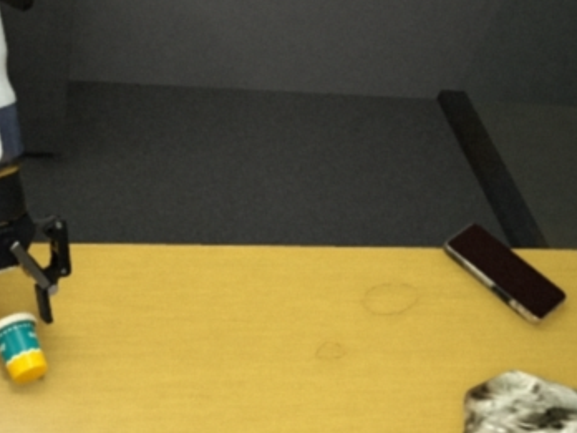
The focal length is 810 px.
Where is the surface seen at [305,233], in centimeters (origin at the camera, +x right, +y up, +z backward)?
(5.1, -5.1, -247.1)

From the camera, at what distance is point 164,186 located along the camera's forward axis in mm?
2449

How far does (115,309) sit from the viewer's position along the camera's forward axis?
874mm

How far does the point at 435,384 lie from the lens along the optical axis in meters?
0.92

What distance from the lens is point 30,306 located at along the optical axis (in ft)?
2.78

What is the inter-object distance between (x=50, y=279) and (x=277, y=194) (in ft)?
5.92

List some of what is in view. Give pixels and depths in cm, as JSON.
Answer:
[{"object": "black phone", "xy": [528, 292], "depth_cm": 104.3}, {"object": "crumpled cloth", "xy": [491, 403], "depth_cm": 91.3}, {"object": "teal yellow clay tub", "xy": [22, 355], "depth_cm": 76.0}]

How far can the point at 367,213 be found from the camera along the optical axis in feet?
8.54

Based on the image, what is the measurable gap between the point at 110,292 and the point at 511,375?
1.539 ft

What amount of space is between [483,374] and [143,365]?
0.39m

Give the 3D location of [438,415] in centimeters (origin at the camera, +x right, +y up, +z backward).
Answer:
(16.3, -21.8, -89.5)

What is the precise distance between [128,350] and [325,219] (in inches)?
67.72

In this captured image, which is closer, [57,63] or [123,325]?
[123,325]

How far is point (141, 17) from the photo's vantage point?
8.413 ft

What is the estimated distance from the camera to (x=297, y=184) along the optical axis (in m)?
2.61

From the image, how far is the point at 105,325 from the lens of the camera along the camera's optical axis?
0.85 metres

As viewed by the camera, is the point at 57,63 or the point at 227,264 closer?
the point at 227,264
